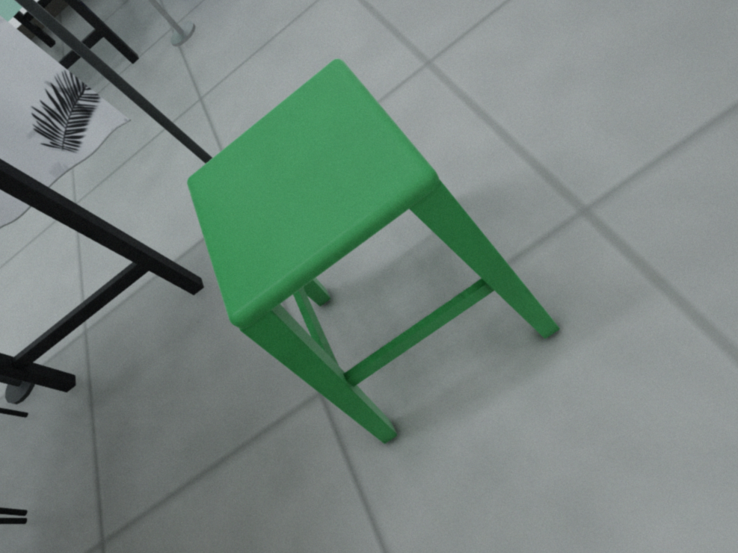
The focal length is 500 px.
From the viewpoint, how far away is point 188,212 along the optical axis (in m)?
1.456

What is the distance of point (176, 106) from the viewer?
1762mm

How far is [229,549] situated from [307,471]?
20.8 centimetres

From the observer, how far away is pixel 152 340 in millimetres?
1286

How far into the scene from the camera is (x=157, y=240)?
1466 millimetres

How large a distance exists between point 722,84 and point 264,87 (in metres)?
1.183

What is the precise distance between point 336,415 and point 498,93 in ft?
2.541

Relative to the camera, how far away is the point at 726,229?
0.787 metres

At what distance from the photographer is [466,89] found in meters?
1.166

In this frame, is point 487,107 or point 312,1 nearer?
point 487,107

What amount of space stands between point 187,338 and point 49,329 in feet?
1.067

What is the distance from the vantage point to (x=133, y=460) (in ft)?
3.732

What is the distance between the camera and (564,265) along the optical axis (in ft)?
2.884

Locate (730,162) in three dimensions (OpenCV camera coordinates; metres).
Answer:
(0.591, -0.186, 0.828)

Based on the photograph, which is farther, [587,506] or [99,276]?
[99,276]

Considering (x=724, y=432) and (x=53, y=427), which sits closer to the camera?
(x=724, y=432)

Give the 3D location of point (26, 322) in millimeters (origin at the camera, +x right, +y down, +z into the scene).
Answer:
(-1099, 148, 1600)

